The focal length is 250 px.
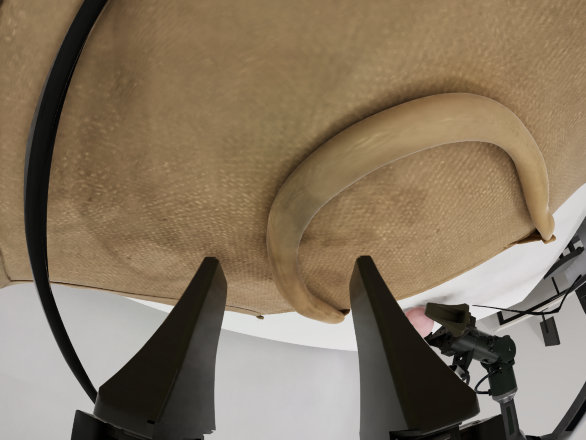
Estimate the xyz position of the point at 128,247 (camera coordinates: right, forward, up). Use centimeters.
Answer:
(-8.5, 11.1, -1.4)

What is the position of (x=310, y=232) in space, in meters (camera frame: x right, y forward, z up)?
(0.008, 0.119, -0.006)

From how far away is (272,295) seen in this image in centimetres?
20.2

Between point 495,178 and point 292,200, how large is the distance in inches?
3.68

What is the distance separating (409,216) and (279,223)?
2.48 inches

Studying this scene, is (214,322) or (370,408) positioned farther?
(214,322)

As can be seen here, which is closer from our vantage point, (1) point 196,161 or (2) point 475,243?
(1) point 196,161

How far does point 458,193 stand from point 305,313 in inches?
4.14

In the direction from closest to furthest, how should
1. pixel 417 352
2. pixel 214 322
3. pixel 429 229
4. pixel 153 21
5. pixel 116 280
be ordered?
pixel 153 21 < pixel 417 352 < pixel 214 322 < pixel 429 229 < pixel 116 280

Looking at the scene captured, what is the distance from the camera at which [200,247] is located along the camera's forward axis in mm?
128

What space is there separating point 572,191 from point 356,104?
0.189 metres

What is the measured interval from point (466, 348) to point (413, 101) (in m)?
0.461

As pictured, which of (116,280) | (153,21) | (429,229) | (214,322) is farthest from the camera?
(116,280)

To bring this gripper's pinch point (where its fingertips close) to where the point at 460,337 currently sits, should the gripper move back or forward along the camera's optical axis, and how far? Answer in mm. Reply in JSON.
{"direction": "forward", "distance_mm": 218}

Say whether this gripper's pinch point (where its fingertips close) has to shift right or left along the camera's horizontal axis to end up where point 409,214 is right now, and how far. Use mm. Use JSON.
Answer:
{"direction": "right", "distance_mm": 56}

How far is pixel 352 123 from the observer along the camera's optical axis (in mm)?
68

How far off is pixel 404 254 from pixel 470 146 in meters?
0.073

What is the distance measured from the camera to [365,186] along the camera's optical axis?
9.8cm

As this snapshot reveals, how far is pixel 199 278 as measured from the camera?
3.46 inches

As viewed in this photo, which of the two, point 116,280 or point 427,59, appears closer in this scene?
point 427,59

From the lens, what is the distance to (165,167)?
7.4 centimetres

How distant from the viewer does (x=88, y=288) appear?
0.432ft

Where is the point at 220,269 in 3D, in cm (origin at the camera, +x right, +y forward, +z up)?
(-3.0, 10.1, -2.1)

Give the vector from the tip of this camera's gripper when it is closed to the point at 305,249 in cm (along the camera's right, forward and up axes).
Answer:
(0.9, 2.3, 0.8)

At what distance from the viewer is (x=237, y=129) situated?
0.068 meters

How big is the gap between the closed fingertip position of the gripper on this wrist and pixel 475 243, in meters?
0.114

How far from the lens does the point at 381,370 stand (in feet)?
0.212
